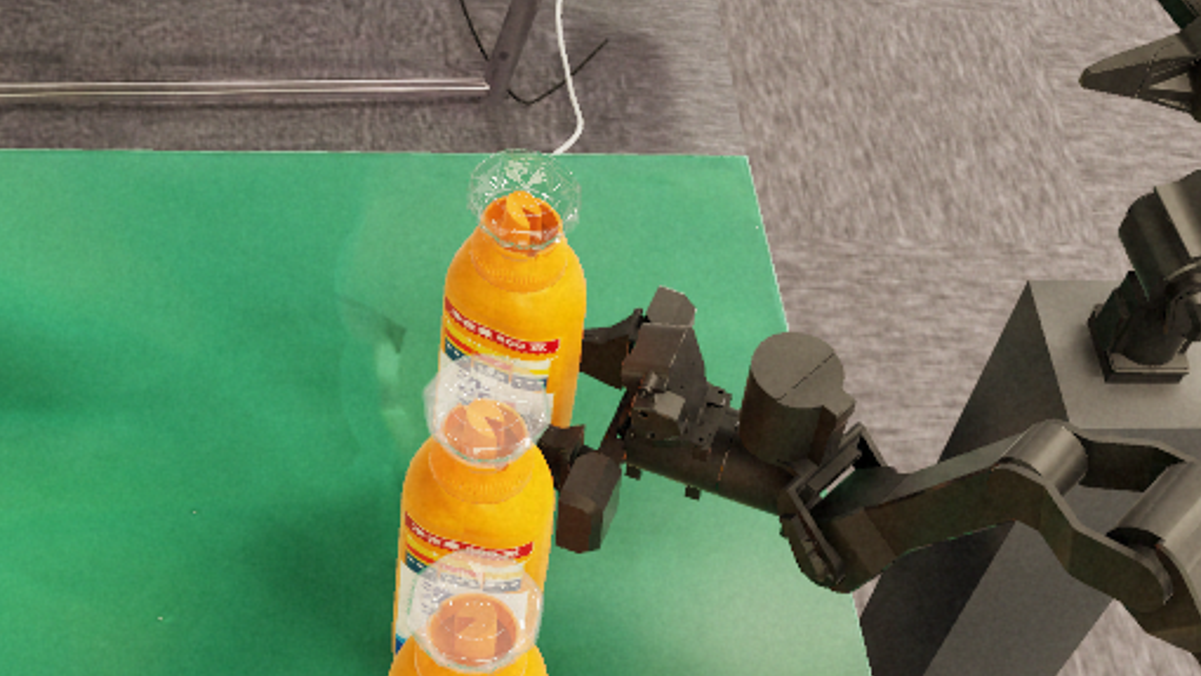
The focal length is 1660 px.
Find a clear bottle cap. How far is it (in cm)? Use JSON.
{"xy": [535, 206], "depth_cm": 92.6}
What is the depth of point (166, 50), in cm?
229.8
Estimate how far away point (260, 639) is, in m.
1.090
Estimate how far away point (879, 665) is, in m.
1.668
